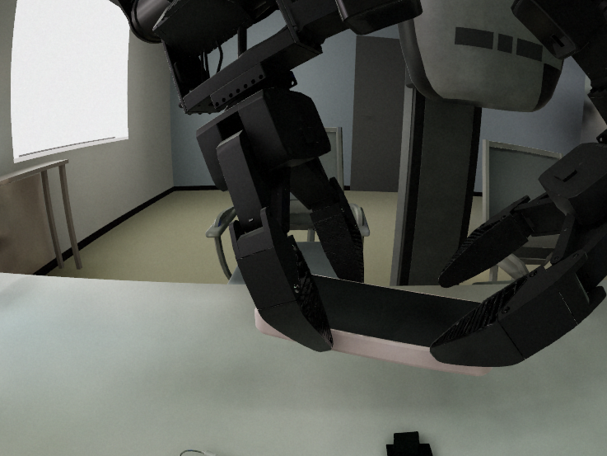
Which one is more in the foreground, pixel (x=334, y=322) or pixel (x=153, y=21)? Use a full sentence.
Between pixel (x=334, y=322) and pixel (x=153, y=21), the one that comes first in depth is pixel (x=334, y=322).
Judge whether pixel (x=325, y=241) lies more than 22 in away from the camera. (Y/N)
N
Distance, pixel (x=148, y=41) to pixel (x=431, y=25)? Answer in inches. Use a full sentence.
Going straight from pixel (x=148, y=41) to pixel (x=431, y=25) covers 14.7 in.
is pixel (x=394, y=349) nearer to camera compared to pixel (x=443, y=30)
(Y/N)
Y
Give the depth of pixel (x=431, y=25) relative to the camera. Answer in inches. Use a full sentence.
The camera sees pixel (x=431, y=25) at a depth of 15.4 in.
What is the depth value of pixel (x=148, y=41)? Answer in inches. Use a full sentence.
Pixel (x=148, y=41) is at a depth of 15.8 in.
